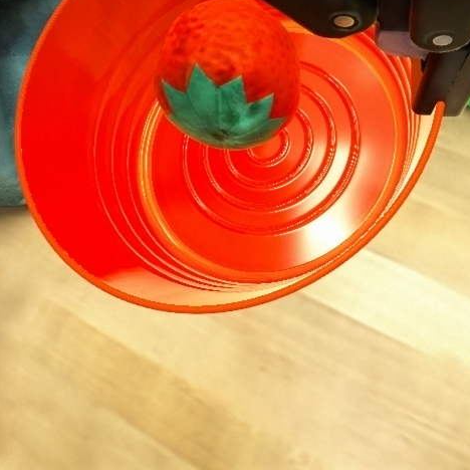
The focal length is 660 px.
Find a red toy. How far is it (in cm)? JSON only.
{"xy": [232, 59], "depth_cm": 17.9}
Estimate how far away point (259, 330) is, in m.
0.266
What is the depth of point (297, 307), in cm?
26.5
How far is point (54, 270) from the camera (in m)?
0.300
